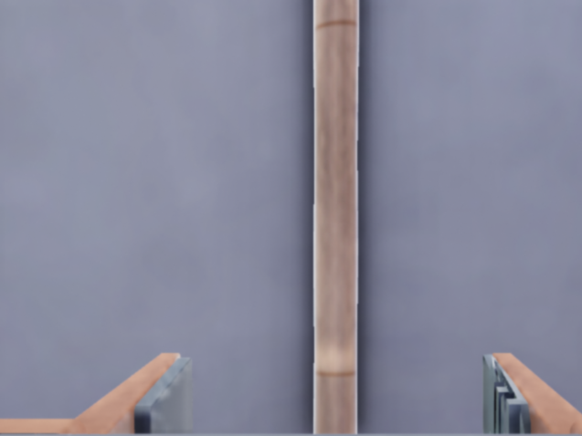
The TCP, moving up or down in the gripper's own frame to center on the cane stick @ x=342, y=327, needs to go 1.7 centimetres down.
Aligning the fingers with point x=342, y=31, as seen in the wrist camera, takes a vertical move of 11.5 centimetres up.
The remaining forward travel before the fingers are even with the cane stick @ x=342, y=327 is 16.8 centimetres.
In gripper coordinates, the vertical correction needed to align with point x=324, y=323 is 1.6 centimetres down.
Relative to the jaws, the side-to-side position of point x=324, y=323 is 0.8 centimetres left.
